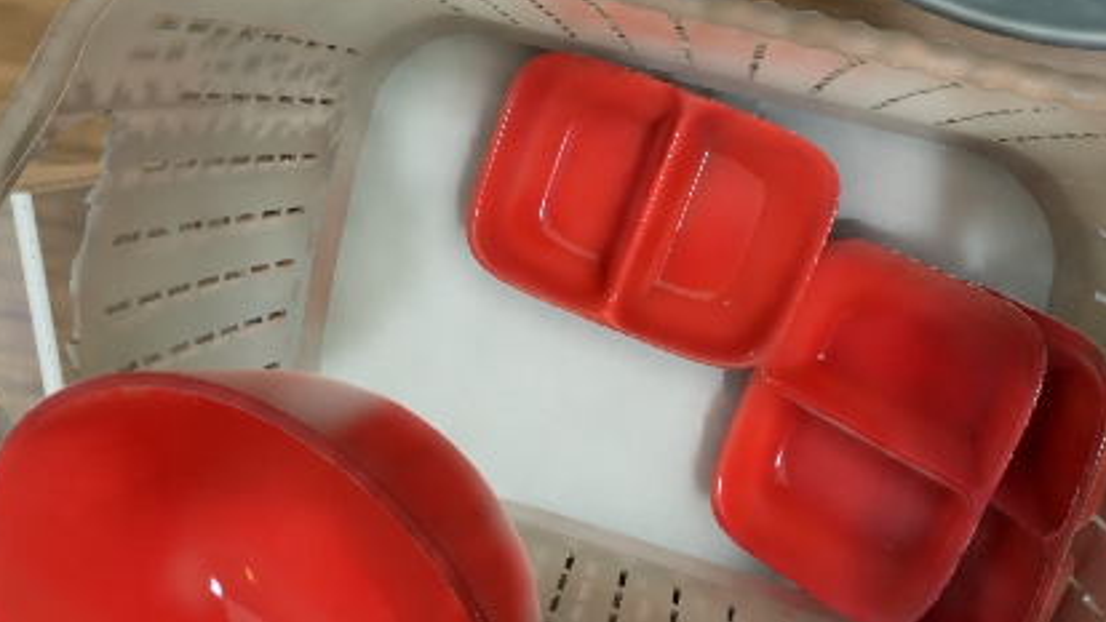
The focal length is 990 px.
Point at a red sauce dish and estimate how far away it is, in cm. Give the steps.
Location: (858, 487)
Opposite edges: (796, 584), (950, 275)
Size in the image = √((950 − 796)² + (584 − 275)²) = 345 px
Actual size ≈ 8.6 cm
Distance from the camera = focal length × actual size / size in the image = 990 × 8.6 / 345 = 24.7 cm
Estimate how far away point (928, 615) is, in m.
0.239
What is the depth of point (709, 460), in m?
0.270
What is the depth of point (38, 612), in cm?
14.6
